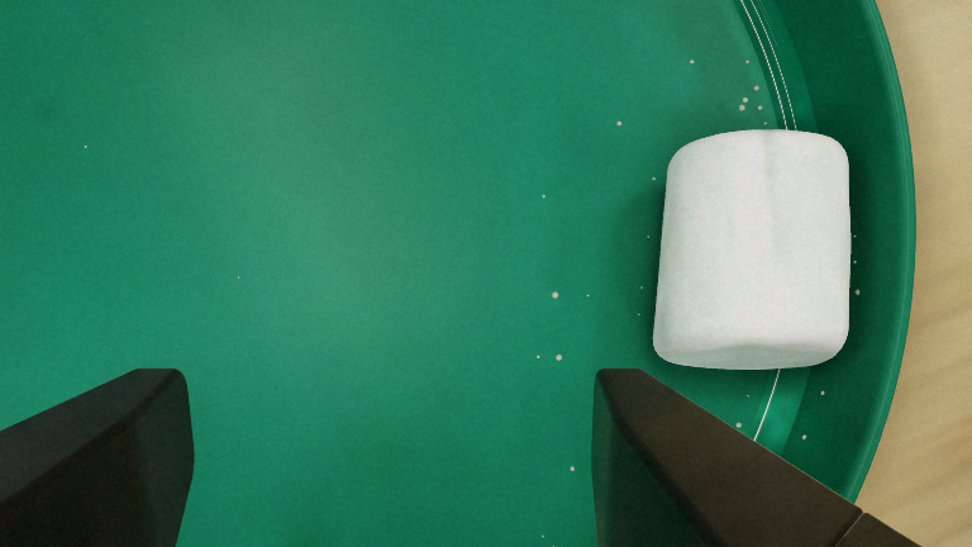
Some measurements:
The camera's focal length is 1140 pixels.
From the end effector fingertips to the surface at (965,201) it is 12cm.
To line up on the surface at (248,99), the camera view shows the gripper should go up.
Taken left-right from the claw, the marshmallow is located 4cm to the right.
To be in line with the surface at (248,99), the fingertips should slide 3cm to the left.
